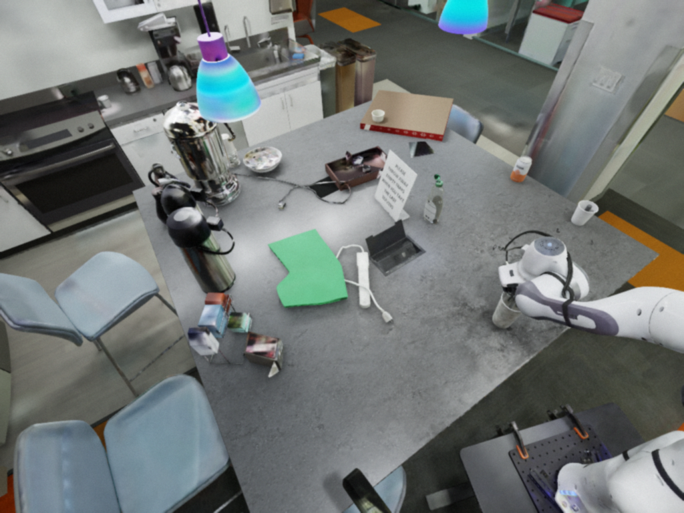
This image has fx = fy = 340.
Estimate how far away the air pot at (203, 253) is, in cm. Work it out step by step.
True size ~ 18.9 cm
Opposite edges: (184, 260), (230, 233)
Apparent size = sqrt((230 - 184)**2 + (260 - 233)**2) = 53 px
Distance = focal length * true size / apparent size = 340 * 18.9 / 53 = 121.2 cm
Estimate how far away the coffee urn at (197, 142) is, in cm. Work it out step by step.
True size ~ 49.2 cm
Opposite edges: (179, 101), (224, 204)
Apparent size = sqrt((224 - 179)**2 + (204 - 101)**2) = 112 px
Distance = focal length * true size / apparent size = 340 * 49.2 / 112 = 149.4 cm
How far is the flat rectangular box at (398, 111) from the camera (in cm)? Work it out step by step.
True size ~ 50.6 cm
Opposite edges: (368, 107), (448, 120)
Apparent size = sqrt((448 - 368)**2 + (120 - 107)**2) = 81 px
Distance = focal length * true size / apparent size = 340 * 50.6 / 81 = 212.4 cm
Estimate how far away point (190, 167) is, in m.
1.555
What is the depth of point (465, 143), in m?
1.987
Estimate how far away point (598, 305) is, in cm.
71.3
